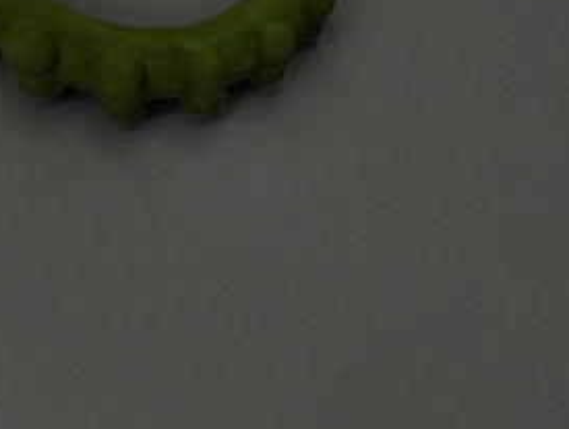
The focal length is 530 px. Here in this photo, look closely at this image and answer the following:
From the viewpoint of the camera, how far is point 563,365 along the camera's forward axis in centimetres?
8.8

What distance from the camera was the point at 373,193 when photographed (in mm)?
88

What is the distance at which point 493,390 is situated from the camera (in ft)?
0.28

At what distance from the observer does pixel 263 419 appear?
2.95 inches

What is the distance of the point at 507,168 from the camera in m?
0.10

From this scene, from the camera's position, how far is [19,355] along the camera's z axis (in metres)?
0.07

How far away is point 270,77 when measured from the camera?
8.3cm

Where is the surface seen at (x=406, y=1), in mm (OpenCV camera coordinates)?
(24, -42, 101)

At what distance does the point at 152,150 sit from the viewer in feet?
0.27

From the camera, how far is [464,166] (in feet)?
0.31
